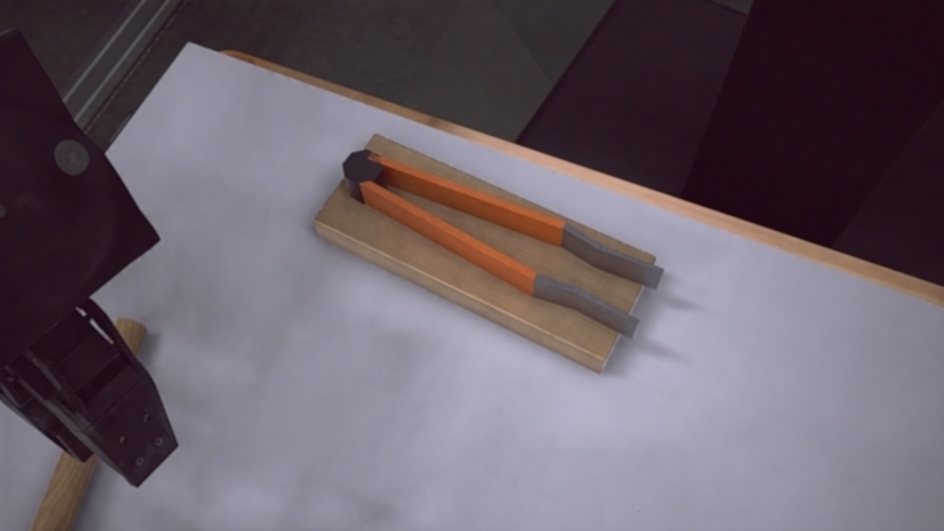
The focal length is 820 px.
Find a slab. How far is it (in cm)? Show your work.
Position in the image: (354, 238)
Edge pixels: (325, 203), (606, 363)
Size in the image = √((606 − 325)² + (363 − 203)²) = 323 px
Physical size ≈ 19.9 cm
Distance from the camera = focal length × physical size / size in the image = 820 × 19.9 / 323 = 50.5 cm
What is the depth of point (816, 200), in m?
0.770
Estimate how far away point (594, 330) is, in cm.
47.6
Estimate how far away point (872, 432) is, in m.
0.468
